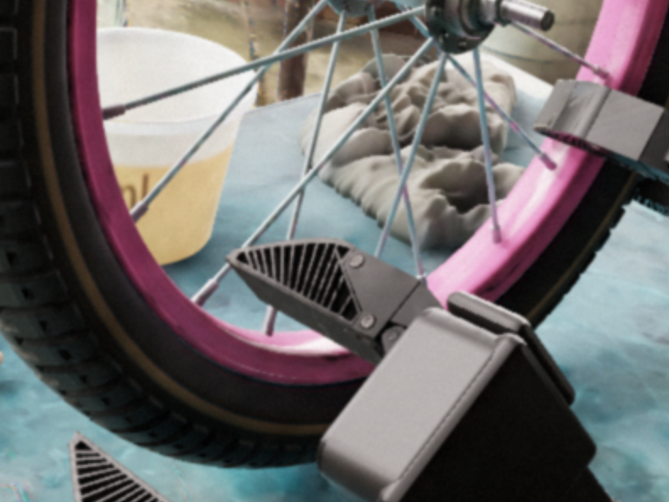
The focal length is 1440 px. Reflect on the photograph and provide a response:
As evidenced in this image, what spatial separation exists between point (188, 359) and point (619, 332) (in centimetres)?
28.5

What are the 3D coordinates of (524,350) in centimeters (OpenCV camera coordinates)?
(3.7, 1.9, 27.7)

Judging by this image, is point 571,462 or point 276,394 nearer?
point 571,462

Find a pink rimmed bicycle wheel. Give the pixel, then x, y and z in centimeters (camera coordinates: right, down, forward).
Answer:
(12, 223), at (-9.3, -0.8, 42.9)

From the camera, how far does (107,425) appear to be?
0.501 m

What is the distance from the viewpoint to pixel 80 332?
0.462 m

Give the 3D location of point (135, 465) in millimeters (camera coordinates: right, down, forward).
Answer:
(-80, 87, 590)

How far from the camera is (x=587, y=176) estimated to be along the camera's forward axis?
0.650 meters

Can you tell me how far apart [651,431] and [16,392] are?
27.9 cm

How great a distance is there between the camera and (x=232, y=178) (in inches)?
32.42

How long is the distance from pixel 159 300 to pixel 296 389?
0.283 feet

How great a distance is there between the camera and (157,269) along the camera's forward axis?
48.6cm

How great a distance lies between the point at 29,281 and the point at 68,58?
0.224 feet

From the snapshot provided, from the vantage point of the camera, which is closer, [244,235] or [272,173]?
[244,235]

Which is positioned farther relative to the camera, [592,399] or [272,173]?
[272,173]

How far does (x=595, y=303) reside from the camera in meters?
0.737

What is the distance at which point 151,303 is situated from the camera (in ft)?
1.595

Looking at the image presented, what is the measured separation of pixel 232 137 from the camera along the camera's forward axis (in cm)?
71.9
